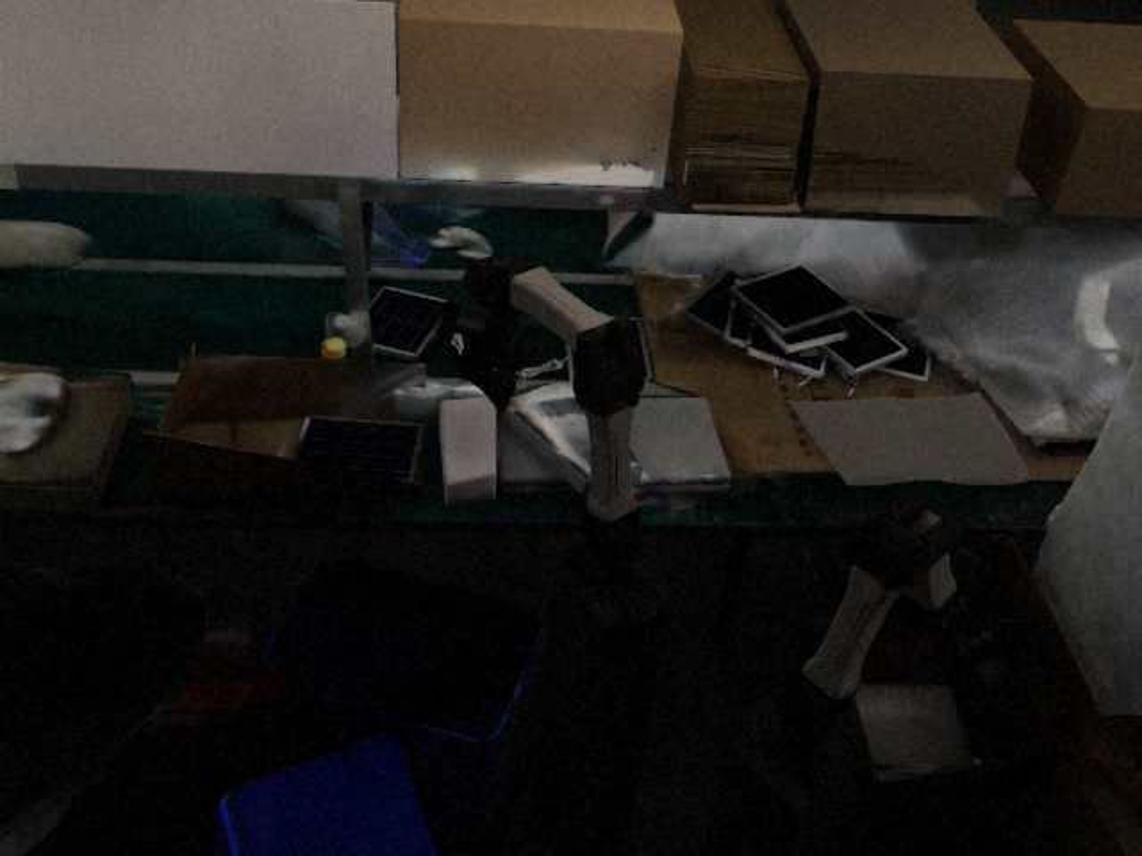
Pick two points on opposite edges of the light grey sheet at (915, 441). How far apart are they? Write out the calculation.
Physical size ~ 37.8 cm
Edges: (819, 447), (1008, 436)
Apparent size = sqrt((1008 - 819)**2 + (447 - 436)**2) = 189 px
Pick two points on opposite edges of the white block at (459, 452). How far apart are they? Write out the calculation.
Physical size ~ 9.7 cm
Edges: (441, 452), (495, 452)
Apparent size = 495 - 441 = 54 px
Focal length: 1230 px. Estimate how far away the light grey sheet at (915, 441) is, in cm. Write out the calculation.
Distance = focal length * physical size / apparent size = 1230 * 37.8 / 189 = 246.0 cm
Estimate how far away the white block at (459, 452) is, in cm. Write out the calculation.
Distance = focal length * physical size / apparent size = 1230 * 9.7 / 54 = 220.9 cm
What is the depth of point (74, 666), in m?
1.91
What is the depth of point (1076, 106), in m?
2.16
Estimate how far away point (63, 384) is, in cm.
222.4
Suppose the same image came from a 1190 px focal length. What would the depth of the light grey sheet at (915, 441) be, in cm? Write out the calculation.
Distance = focal length * physical size / apparent size = 1190 * 37.8 / 189 = 238.0 cm
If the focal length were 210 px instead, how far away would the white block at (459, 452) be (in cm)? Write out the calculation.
Distance = focal length * physical size / apparent size = 210 * 9.7 / 54 = 37.7 cm
